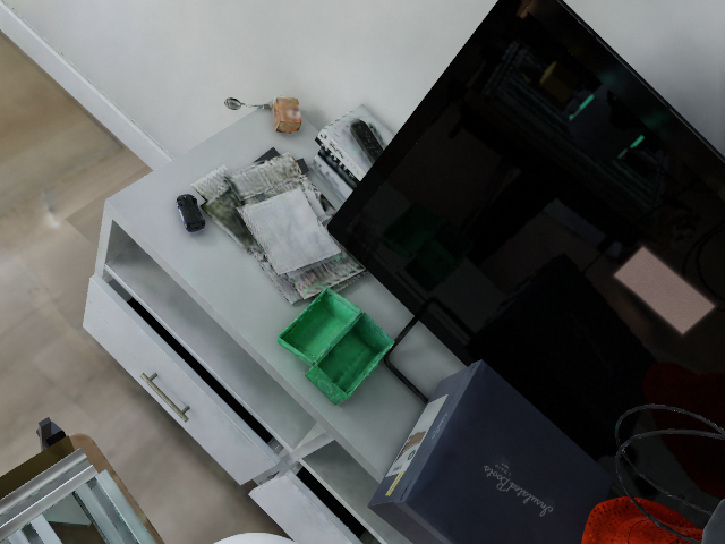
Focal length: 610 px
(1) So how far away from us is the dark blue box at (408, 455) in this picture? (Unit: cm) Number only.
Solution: 97.3
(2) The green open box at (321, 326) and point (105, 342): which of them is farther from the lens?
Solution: point (105, 342)
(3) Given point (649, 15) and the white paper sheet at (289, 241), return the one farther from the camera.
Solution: white paper sheet at (289, 241)
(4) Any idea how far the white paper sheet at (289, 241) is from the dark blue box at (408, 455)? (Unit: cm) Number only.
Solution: 42.3
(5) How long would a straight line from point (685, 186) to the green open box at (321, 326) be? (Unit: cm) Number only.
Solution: 60.3
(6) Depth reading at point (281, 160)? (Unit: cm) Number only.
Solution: 119.4
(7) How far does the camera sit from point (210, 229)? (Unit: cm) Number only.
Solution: 106.8
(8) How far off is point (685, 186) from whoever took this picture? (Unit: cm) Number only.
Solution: 71.5
